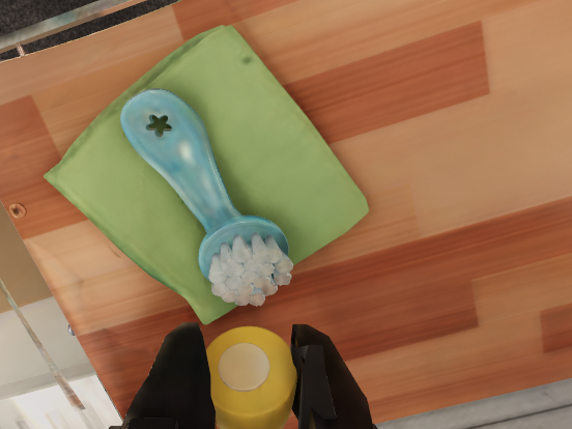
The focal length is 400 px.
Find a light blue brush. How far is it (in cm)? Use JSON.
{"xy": [241, 258], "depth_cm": 15.7}
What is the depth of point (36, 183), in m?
0.180
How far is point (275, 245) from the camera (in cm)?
16.1
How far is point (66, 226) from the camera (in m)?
0.186
